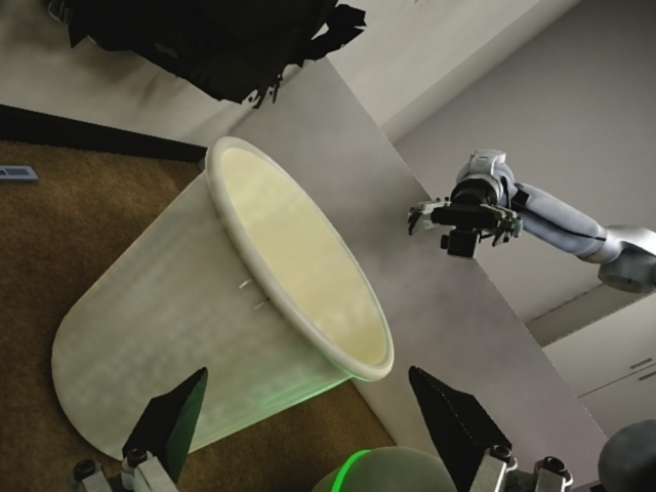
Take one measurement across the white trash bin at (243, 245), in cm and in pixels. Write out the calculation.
Real size: about 33.5 cm
Opposite edges: (52, 354), (343, 241)
Apparent size = sqrt((343 - 52)^2 + (354 - 241)^2) = 312 px
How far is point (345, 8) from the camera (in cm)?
53.0
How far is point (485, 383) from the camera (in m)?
0.830
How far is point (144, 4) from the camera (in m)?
0.351
